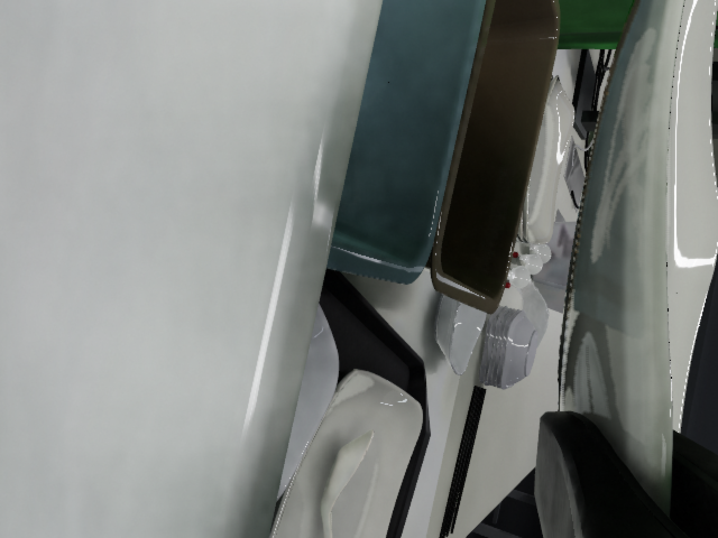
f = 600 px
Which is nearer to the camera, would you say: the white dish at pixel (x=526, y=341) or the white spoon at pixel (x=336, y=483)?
white spoon
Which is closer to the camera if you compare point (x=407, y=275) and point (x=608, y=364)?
point (x=608, y=364)
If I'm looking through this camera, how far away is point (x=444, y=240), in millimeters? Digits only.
596
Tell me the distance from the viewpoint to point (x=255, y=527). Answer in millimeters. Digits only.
136
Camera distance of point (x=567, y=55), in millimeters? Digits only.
1137
